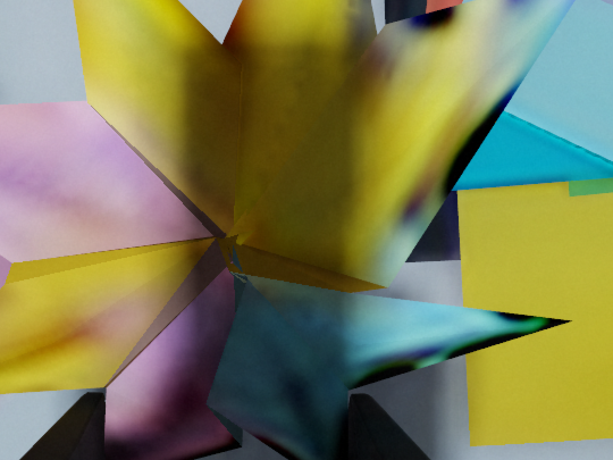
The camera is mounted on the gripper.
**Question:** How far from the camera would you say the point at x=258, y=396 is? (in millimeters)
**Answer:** around 96 millimeters

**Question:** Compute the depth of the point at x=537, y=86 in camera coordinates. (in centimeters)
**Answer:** around 19.0 centimeters

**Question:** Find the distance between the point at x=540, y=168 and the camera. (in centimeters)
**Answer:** around 19.8 centimeters

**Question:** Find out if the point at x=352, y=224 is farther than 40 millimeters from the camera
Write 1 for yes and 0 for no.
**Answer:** 1

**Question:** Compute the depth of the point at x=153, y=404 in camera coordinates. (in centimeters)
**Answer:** around 9.6 centimeters

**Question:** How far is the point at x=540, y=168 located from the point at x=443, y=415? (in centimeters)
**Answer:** around 8.1 centimeters

